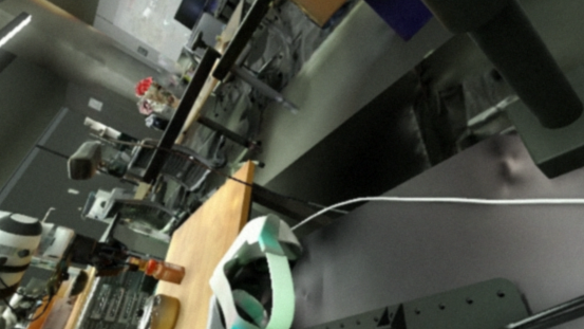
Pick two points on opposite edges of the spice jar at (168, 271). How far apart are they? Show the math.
Actual size ≈ 8.4 cm
Edges: (155, 268), (183, 276)
Size in pixels = √((183 - 155)² + (276 - 268)²) = 29 px
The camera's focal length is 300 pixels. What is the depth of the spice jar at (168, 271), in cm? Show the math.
Depth = focal length × actual size / size in pixels = 300 × 8.4 / 29 = 86.9 cm
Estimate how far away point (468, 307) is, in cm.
25.3
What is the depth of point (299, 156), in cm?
231.3
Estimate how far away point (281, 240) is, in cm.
44.7
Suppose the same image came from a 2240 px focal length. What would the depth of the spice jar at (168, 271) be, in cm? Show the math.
Depth = focal length × actual size / size in pixels = 2240 × 8.4 / 29 = 648.8 cm
